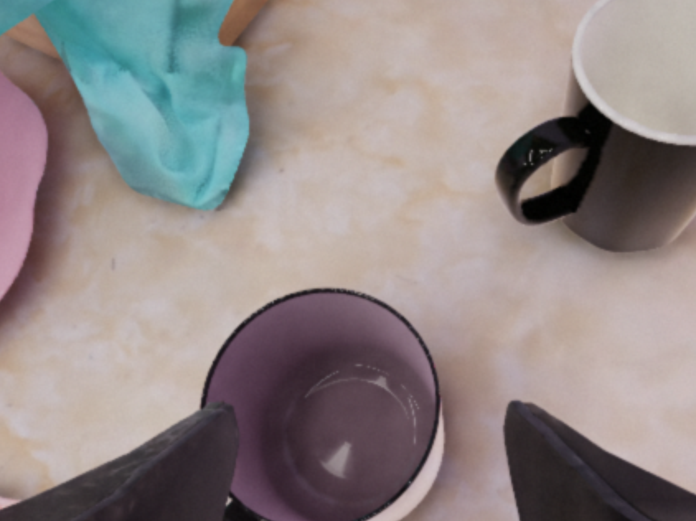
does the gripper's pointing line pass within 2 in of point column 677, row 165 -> no
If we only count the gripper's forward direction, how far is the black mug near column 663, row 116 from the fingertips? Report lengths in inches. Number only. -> 8.2
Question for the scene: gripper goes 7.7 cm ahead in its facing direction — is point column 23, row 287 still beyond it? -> yes
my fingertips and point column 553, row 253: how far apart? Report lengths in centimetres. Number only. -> 21.6
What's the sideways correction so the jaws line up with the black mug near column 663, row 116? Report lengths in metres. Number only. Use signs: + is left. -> -0.152
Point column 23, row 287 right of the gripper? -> no
